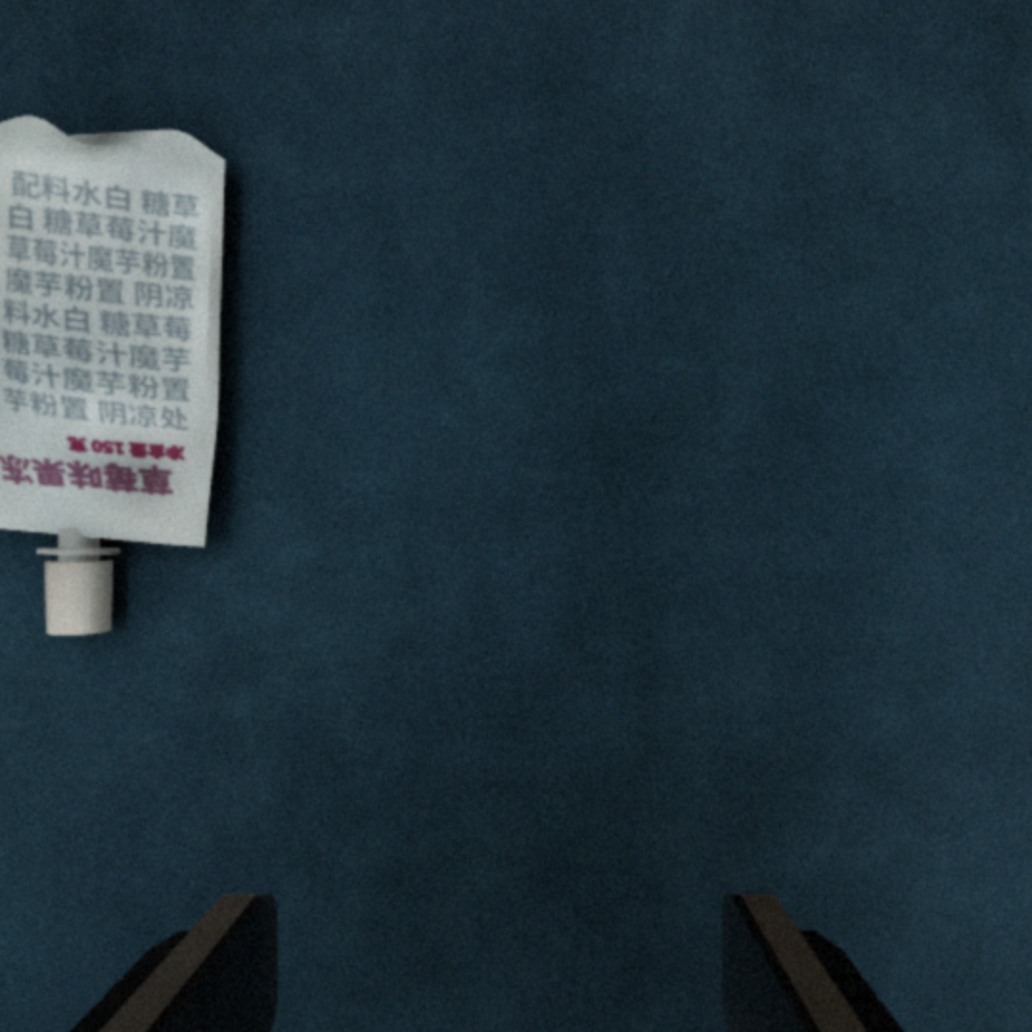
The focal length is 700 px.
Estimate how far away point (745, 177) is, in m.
0.204
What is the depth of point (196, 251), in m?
0.192
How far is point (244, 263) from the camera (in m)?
0.206
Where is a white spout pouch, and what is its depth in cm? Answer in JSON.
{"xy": [60, 228], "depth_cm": 18.4}
